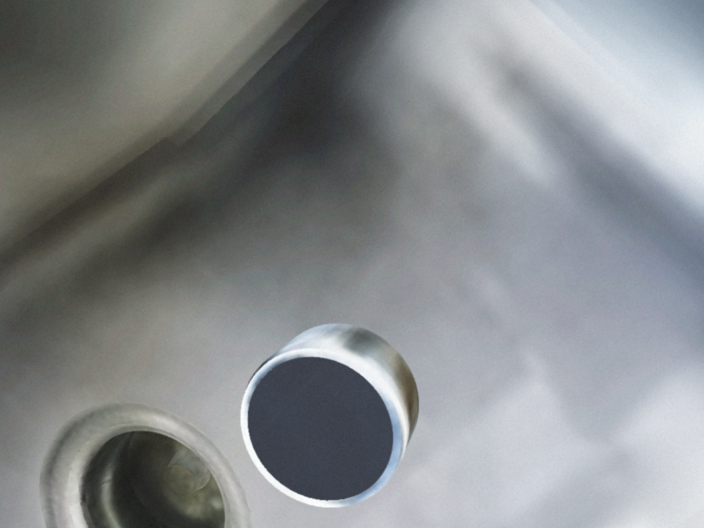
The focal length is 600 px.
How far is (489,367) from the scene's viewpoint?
0.240 m

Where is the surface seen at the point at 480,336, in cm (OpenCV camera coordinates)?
(5.2, 2.9, 23.9)

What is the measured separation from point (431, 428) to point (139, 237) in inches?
6.00

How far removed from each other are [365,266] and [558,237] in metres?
0.077

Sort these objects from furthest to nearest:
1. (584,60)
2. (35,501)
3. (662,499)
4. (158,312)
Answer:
(35,501) > (158,312) > (662,499) > (584,60)

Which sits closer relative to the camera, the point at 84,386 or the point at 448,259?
the point at 448,259

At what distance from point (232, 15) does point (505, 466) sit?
203mm

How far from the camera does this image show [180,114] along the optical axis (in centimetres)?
24.2

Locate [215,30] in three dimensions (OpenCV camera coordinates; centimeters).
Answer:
(-4.7, -8.2, 21.6)

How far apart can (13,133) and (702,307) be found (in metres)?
0.247

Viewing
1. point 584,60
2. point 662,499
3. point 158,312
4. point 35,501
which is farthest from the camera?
point 35,501

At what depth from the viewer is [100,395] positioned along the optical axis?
0.971ft

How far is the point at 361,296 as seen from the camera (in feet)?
0.822

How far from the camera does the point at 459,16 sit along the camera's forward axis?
221 mm

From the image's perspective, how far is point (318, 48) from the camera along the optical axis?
0.236m

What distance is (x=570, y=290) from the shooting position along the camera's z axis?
0.226 meters

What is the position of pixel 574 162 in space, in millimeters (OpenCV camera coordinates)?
(82, -37, 218)

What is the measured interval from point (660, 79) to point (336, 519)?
0.723 feet

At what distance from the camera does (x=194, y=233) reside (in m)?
0.267

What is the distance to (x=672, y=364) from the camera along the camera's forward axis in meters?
0.220

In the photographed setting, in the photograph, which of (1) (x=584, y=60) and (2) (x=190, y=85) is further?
(2) (x=190, y=85)

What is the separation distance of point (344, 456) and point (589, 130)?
15.2 cm

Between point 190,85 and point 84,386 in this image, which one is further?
point 84,386
